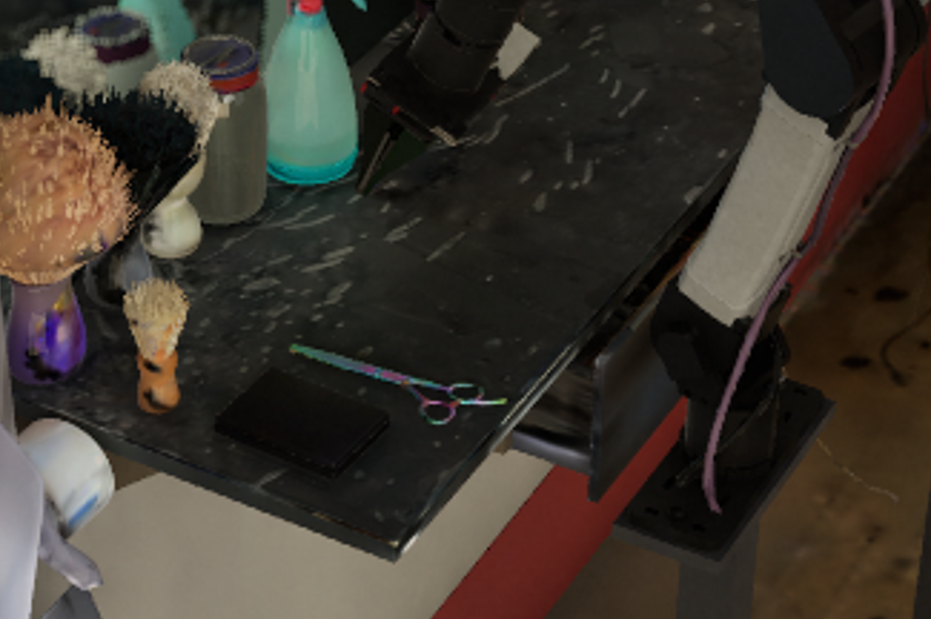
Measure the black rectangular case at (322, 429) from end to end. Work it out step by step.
True size ≈ 10.9 cm
Edges: (238, 395), (369, 449)
Size in the image = √((369 - 238)² + (449 - 395)²) = 142 px
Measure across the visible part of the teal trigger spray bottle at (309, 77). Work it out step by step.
True size ≈ 14.5 cm
Edges: (308, 17), (313, 183)
Size in the image = √((313 - 308)² + (183 - 17)²) = 166 px
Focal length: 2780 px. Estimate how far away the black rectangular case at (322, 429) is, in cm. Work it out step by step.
Distance = focal length × true size / size in the image = 2780 × 10.9 / 142 = 213.4 cm
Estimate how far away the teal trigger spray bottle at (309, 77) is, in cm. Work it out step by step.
Distance = focal length × true size / size in the image = 2780 × 14.5 / 166 = 242.8 cm
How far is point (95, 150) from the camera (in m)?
2.104
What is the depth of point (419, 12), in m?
2.488
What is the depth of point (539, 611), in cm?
339.3
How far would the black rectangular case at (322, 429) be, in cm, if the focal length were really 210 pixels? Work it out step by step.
Distance = focal length × true size / size in the image = 210 × 10.9 / 142 = 16.1 cm
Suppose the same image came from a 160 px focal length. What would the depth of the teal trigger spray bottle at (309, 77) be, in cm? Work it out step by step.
Distance = focal length × true size / size in the image = 160 × 14.5 / 166 = 14.0 cm
